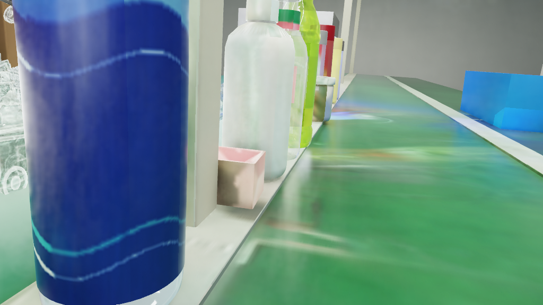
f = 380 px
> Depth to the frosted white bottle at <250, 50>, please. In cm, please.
Its depth is about 33.9 cm.
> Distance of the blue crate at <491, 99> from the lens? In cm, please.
It's roughly 93.0 cm from the lens.
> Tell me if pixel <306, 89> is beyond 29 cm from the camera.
yes
